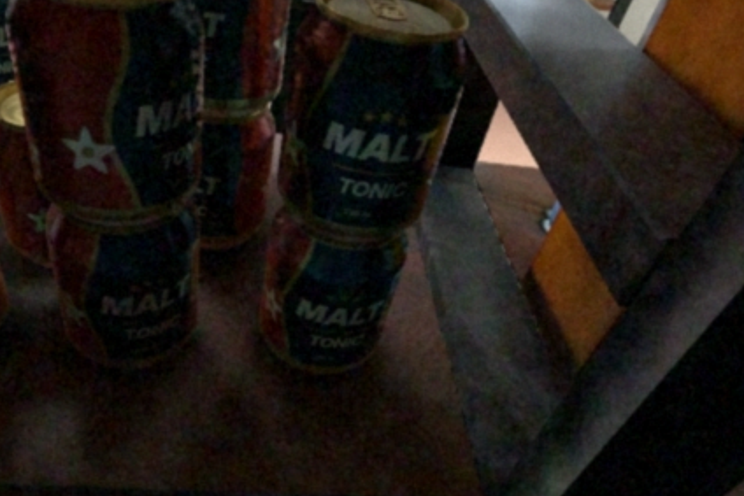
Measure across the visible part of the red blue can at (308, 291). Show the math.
Actual size ~ 6.1 cm
Edges: (263, 281), (389, 309)
Size in pixels = sqrt((389 - 263)**2 + (309 - 281)**2) = 129 px
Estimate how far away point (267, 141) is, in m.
0.331
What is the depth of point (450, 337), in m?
0.348
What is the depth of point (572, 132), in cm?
22.4
